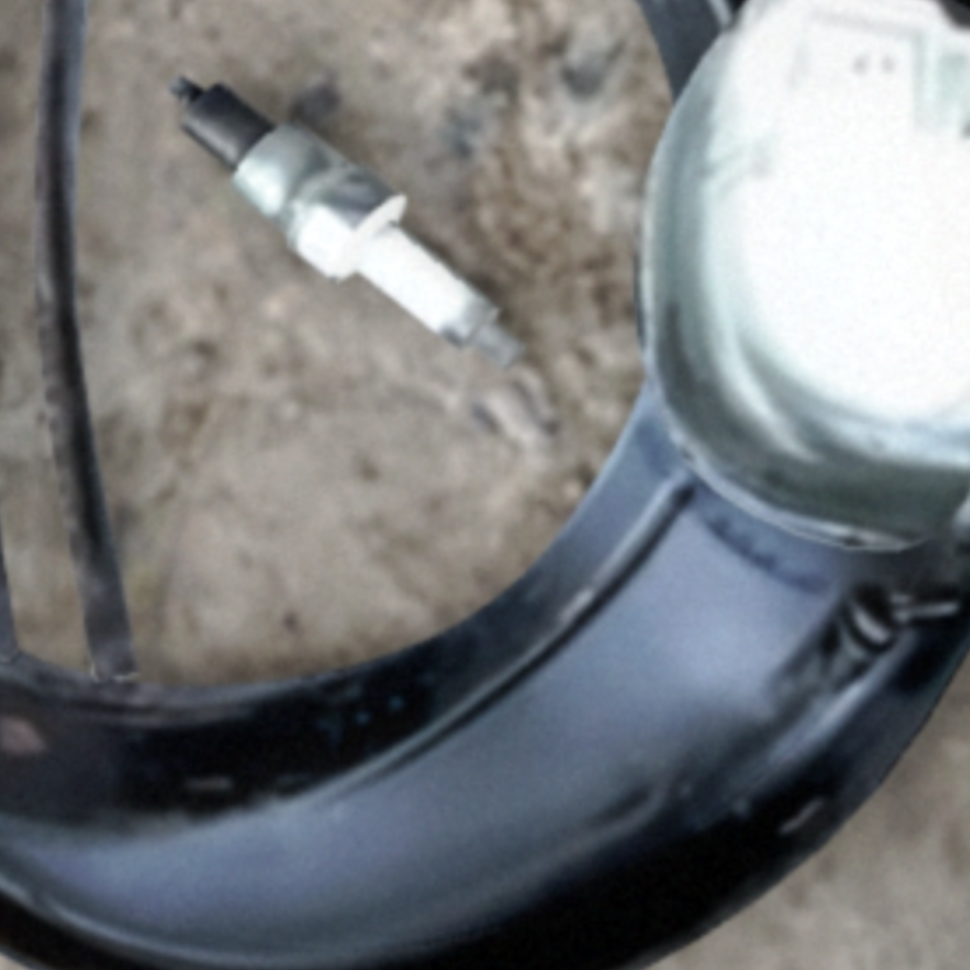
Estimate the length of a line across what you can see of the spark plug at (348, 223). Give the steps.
Real size ≈ 8.7 cm
Opposite edges: (171, 82), (517, 358)
Apparent size = √((517 − 171)² + (358 − 82)²) = 443 px
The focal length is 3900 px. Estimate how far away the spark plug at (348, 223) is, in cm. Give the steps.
Distance = focal length × real size / apparent size = 3900 × 8.7 / 443 = 76.6 cm
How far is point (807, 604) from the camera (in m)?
0.709
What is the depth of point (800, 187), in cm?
71.5
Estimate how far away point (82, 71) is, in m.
0.750
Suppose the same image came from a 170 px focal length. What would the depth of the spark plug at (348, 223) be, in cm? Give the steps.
Distance = focal length × real size / apparent size = 170 × 8.7 / 443 = 3.3 cm
